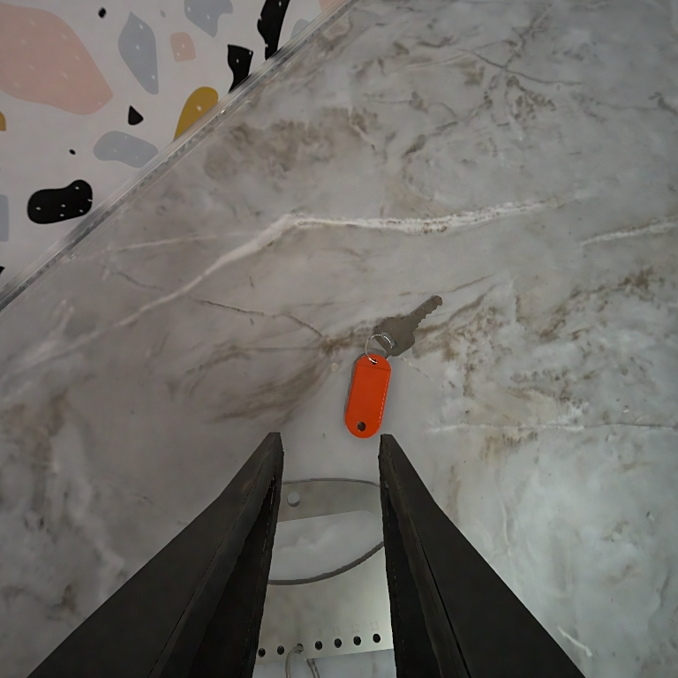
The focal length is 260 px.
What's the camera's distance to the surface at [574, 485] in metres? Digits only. 0.144
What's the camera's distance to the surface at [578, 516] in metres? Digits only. 0.141
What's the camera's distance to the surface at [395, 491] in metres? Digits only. 0.068
